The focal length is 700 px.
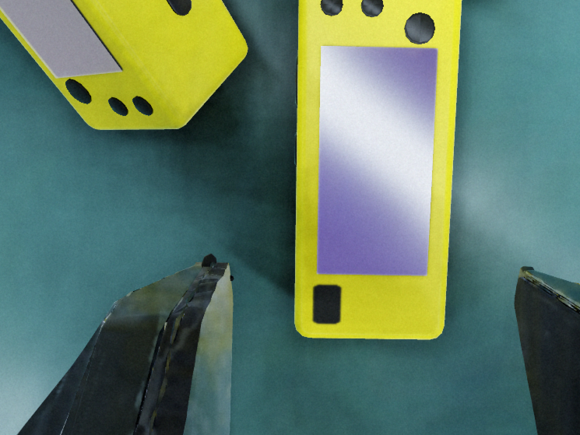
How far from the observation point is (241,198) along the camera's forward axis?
0.449 ft

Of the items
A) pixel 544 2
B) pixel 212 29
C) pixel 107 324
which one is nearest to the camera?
pixel 107 324

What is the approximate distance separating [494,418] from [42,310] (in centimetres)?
9.4

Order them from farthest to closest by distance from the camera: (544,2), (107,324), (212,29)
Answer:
(544,2), (212,29), (107,324)

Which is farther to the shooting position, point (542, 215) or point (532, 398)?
point (542, 215)

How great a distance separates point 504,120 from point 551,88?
11mm

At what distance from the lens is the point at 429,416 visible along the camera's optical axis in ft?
0.469

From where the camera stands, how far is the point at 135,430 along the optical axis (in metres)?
0.061

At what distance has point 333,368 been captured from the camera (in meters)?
0.142

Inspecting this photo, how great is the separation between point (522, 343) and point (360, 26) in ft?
0.178

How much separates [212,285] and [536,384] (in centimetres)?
4.5

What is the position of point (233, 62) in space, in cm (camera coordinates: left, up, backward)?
(0.9, 2.5, -11.2)

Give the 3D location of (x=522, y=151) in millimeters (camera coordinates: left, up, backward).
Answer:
(-45, 13, -134)

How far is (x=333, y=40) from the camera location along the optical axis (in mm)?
112

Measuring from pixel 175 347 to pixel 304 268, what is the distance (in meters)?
0.050

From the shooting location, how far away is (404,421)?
0.470 feet

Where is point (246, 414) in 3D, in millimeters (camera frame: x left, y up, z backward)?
(9, -40, -144)

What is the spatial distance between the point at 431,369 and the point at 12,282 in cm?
8.5

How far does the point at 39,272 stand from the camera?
140 mm

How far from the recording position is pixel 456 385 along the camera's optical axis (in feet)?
0.465

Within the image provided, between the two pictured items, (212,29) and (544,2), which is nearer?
(212,29)

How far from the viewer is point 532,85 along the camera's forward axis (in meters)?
0.132
